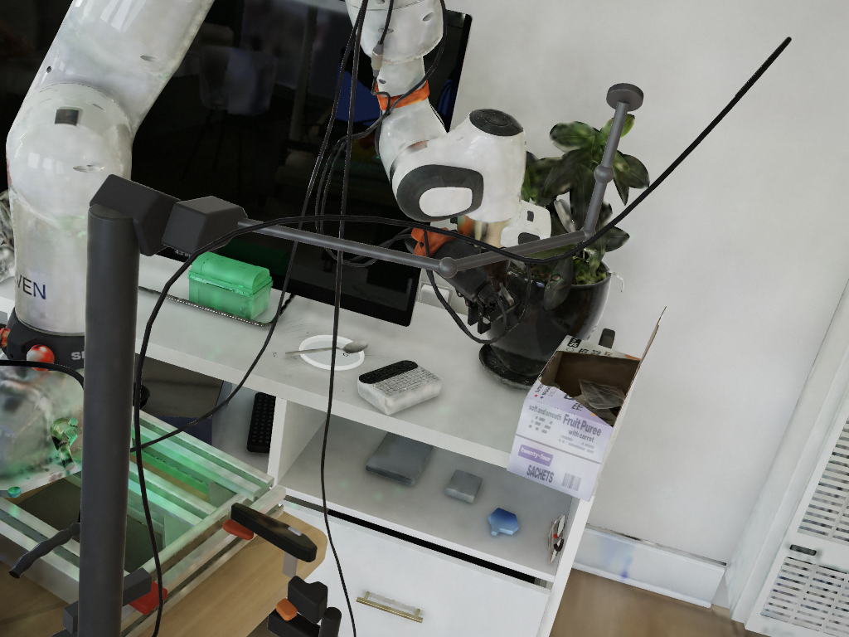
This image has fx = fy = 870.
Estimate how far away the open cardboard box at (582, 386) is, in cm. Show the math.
True size ≈ 15.2 cm
Opposite edges: (542, 371), (628, 404)
Apparent size = √((628 - 542)² + (404 - 371)²) = 92 px
Depth = focal length × true size / apparent size = 870 × 15.2 / 92 = 143.7 cm
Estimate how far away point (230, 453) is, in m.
1.636
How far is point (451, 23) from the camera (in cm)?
145.0
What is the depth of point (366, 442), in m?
1.743
